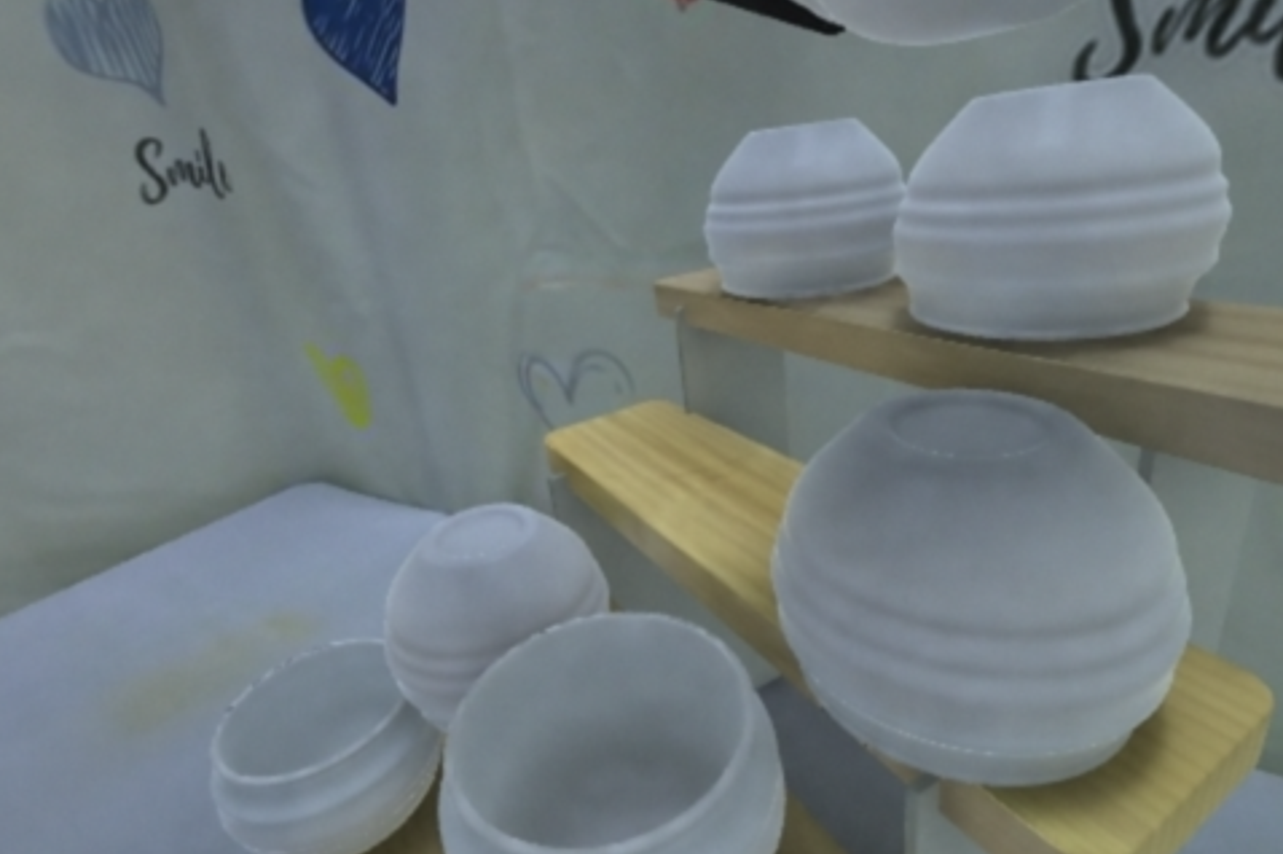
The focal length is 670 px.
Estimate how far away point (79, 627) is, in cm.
42.8
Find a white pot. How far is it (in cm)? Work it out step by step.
Location: (339, 704)
Endpoints: (265, 675), (375, 845)
Apparent span = sqrt((375 - 265)**2 + (845 - 675)**2) = 202 px
Physical span ~ 6.2 cm
Depth = focal length * physical span / apparent span = 670 * 6.2 / 202 = 20.6 cm
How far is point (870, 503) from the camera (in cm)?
9.4
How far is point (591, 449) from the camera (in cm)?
22.5
